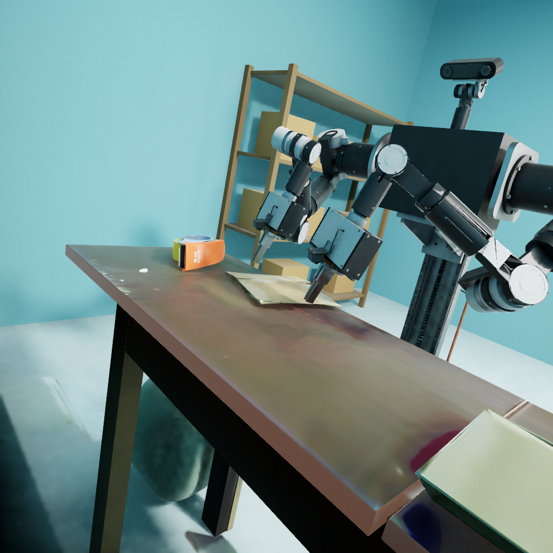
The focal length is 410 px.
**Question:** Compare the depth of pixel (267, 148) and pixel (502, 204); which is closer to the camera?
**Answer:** pixel (502, 204)

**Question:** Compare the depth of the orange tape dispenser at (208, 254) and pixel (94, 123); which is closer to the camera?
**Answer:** the orange tape dispenser at (208, 254)

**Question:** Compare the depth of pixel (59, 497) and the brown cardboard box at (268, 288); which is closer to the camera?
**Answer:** the brown cardboard box at (268, 288)

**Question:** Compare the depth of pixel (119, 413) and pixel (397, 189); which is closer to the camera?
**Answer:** pixel (119, 413)

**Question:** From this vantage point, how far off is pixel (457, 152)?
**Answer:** about 111.7 centimeters

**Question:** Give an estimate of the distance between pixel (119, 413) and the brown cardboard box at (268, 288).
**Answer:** about 39.5 centimeters

